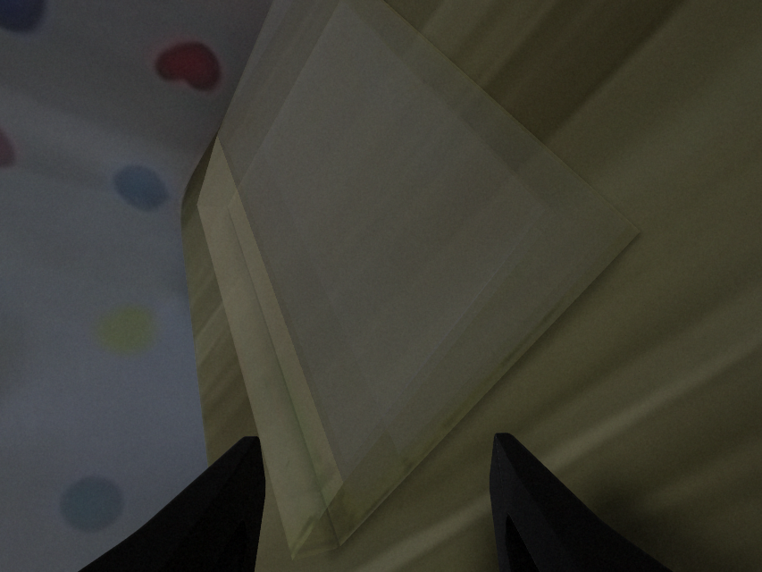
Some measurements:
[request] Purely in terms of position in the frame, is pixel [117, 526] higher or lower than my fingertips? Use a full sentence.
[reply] In the frame, pixel [117, 526] appears lower than the fingertips.
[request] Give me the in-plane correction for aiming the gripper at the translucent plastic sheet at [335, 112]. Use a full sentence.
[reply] Along its own axes, the gripper should go toward the translucent plastic sheet by 16 mm left and 43 mm up.
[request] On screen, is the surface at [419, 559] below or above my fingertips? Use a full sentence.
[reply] In the photo, the surface at [419, 559] is below the fingertips.
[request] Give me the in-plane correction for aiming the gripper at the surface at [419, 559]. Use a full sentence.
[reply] Along its own axes, the gripper should go toward the surface at [419, 559] by 10 mm right and 73 mm down.
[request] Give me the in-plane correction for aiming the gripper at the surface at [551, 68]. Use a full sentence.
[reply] Along its own axes, the gripper should go toward the surface at [551, 68] by 53 mm right and 61 mm up.
